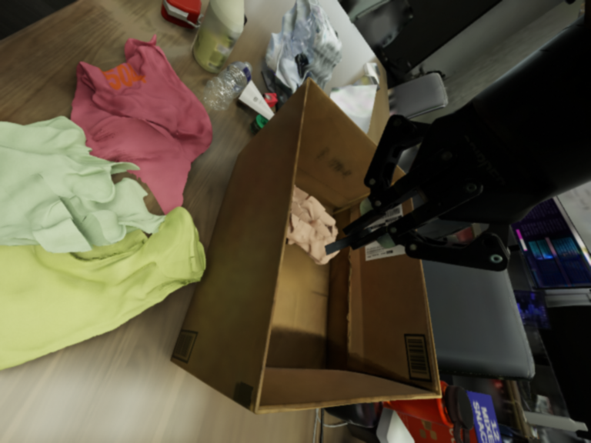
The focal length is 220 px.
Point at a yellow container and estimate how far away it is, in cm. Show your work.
Pixel: (205, 49)
Edges: (200, 26), (236, 40)
Size in the image = √((236 − 200)² + (40 − 26)²) = 39 px
Actual size ≈ 8.7 cm
Distance from the camera = focal length × actual size ÷ size in the image = 220 × 8.7 ÷ 39 = 49.1 cm
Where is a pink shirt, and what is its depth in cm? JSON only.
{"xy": [115, 99], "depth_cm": 39.7}
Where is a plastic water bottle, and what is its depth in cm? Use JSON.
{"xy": [237, 70], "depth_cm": 57.8}
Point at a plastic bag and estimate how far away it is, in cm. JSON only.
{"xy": [295, 60], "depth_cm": 63.6}
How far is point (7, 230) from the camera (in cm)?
26.1
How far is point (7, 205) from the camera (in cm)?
28.0
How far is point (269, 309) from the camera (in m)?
0.21
